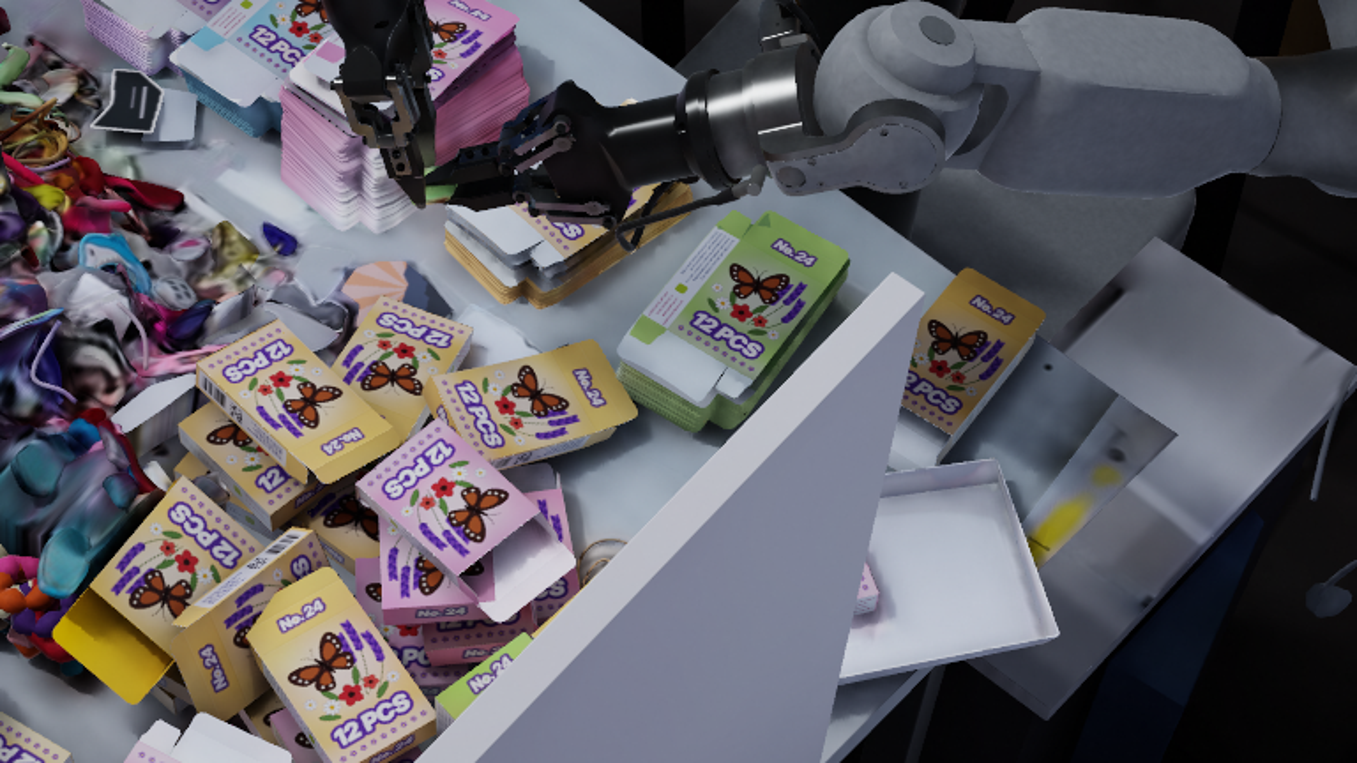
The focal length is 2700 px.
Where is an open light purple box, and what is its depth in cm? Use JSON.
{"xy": [424, 493], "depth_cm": 156.6}
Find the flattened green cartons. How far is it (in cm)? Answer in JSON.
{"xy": [732, 285], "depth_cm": 172.0}
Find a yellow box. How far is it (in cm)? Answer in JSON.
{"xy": [497, 405], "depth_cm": 167.2}
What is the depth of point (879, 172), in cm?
151.0
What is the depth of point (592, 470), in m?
1.694
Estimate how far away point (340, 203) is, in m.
1.789
